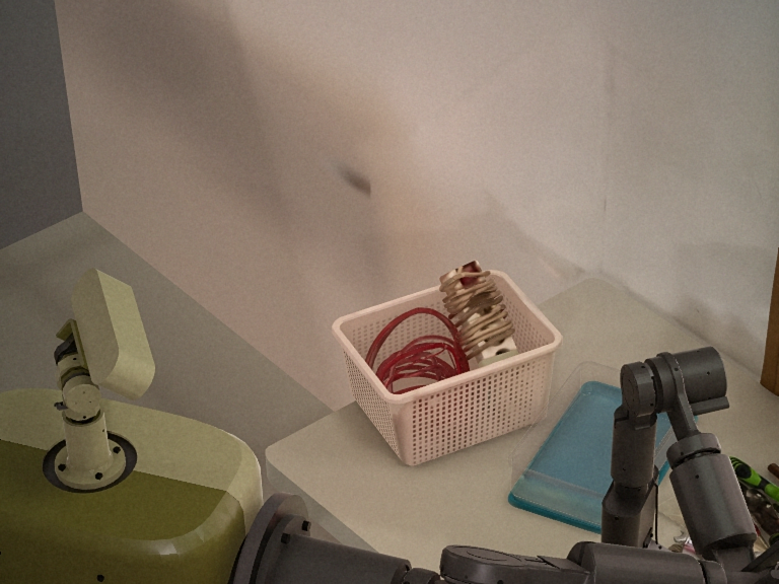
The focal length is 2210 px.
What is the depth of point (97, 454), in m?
2.105
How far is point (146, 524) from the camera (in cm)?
205.8
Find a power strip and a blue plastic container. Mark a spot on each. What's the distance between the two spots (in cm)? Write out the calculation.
Power strip: at (466, 285), depth ≈ 297.1 cm
Blue plastic container: at (543, 512), depth ≈ 281.6 cm
Difference across the image ≈ 30.5 cm
Depth difference = 297.1 - 281.6 = 15.5 cm
Total distance = √(difference across the image² + depth difference²) = √(30.5² + 15.5²) = 34.2 cm
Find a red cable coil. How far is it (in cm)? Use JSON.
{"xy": [457, 353], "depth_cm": 298.3}
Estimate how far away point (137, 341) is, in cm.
201.9
